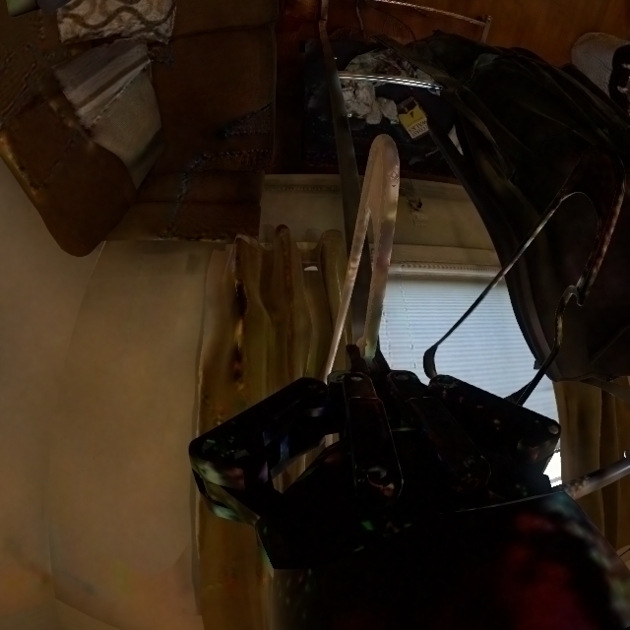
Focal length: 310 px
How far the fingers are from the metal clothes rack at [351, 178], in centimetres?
25.4 cm
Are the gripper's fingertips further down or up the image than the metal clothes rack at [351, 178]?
down
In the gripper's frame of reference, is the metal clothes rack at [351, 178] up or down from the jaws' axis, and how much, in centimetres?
up 12.7 cm
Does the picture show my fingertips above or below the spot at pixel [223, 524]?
above
